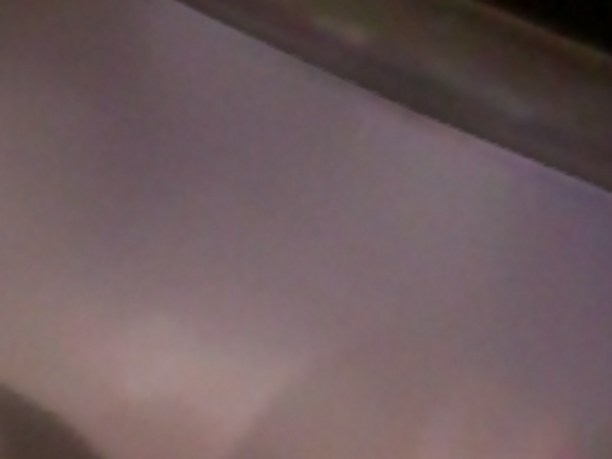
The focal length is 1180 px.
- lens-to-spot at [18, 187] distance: 7 in
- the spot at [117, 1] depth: 7 in
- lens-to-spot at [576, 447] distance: 7 in
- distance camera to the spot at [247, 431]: 7 in
